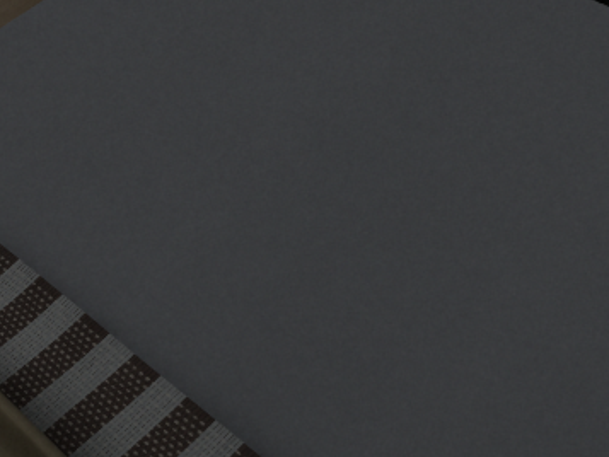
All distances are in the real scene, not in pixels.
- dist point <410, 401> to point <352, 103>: 119 millimetres
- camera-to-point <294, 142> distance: 355 millimetres
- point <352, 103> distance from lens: 363 millimetres
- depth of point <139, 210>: 345 millimetres
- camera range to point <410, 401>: 283 millimetres
